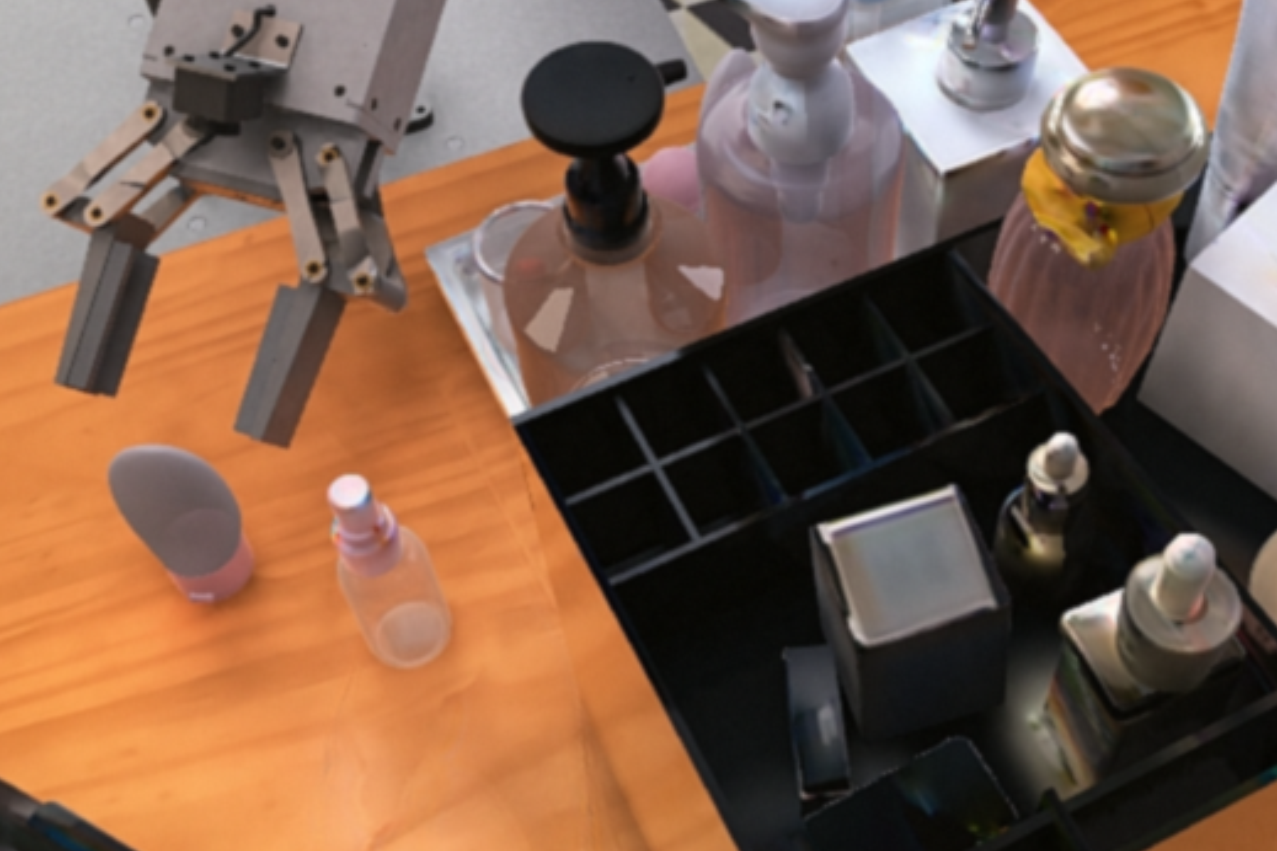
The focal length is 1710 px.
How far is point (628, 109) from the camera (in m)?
0.537
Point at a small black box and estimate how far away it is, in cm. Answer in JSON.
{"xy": [928, 621], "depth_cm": 43.6}
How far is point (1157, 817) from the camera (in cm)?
44.0
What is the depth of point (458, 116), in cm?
125.2
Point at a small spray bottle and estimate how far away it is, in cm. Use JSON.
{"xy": [412, 591], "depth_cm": 60.8}
